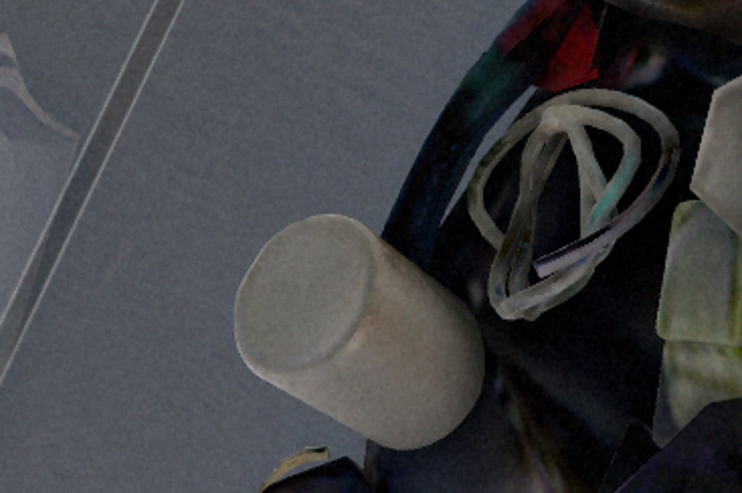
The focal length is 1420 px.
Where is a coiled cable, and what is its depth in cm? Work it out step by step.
Position in the image: (546, 140)
Endpoints: (491, 269), (640, 99)
Size in pixels = √((640 − 491)² + (269 − 99)²) = 226 px
Physical size ≈ 5.5 cm
Distance from the camera = focal length × physical size ÷ size in pixels = 1420 × 5.5 ÷ 226 = 34.6 cm
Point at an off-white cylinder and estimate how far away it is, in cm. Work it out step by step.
Position in the image: (338, 293)
Endpoints: (250, 266), (479, 396)
Size in pixels = √((479 − 250)² + (396 − 266)²) = 263 px
Physical size ≈ 6.4 cm
Distance from the camera = focal length × physical size ÷ size in pixels = 1420 × 6.4 ÷ 263 = 34.6 cm
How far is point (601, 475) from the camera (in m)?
0.32
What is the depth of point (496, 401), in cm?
34.1
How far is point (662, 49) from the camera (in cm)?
34.7
